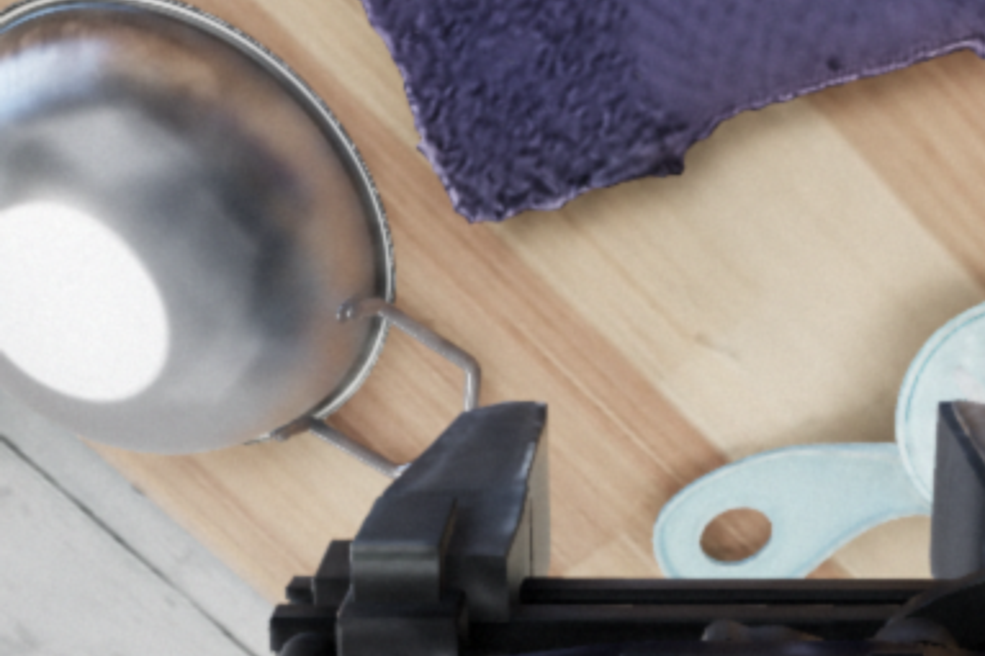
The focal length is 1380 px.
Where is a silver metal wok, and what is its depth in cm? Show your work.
Location: (155, 219)
Edges: (240, 28), (240, 444)
Size in the image = 444 - 28 = 416 px
True size ≈ 7.7 cm
Distance = focal length * true size / size in the image = 1380 * 7.7 / 416 = 25.5 cm
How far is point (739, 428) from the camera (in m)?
0.259
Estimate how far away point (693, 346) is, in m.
0.253
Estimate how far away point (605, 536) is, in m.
0.278
